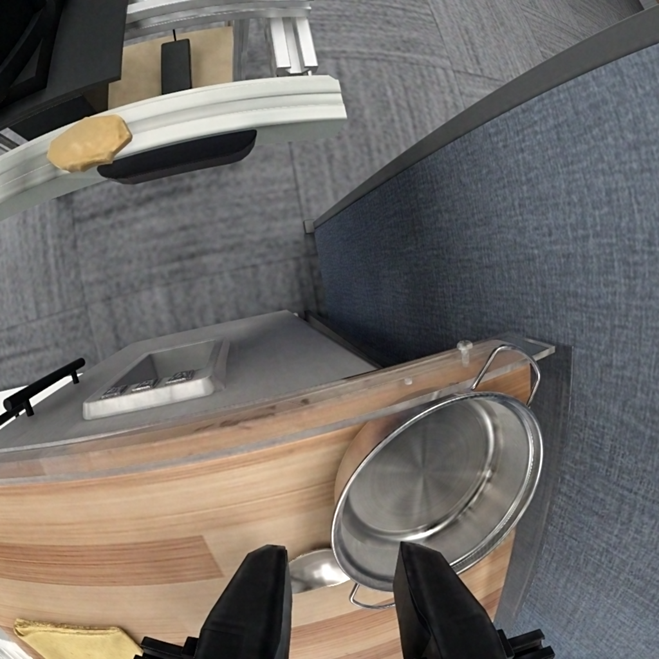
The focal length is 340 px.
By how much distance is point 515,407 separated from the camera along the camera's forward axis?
119 millimetres

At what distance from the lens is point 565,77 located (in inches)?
4.27

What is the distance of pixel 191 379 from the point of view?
9.12 inches

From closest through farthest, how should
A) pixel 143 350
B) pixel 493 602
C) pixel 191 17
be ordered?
pixel 191 17 → pixel 493 602 → pixel 143 350

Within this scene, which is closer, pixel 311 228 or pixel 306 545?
pixel 306 545

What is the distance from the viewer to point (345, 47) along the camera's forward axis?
25.88 inches

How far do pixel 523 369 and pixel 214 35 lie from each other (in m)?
0.813

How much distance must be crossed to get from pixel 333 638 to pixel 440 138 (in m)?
0.362

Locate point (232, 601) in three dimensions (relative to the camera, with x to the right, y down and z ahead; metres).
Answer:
(-0.024, 0.066, 0.062)

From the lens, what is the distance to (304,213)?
0.700 metres

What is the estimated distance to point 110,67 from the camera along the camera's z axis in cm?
8.3

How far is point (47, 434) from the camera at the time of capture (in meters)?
0.179

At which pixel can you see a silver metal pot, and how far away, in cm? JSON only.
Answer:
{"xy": [396, 472], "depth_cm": 13.9}

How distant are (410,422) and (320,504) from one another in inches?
2.49

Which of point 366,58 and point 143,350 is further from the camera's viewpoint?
point 366,58

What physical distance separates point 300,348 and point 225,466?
206 mm

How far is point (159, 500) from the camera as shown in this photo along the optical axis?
11.6 centimetres

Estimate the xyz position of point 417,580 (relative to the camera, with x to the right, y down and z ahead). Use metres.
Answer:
(0.023, 0.065, 0.070)
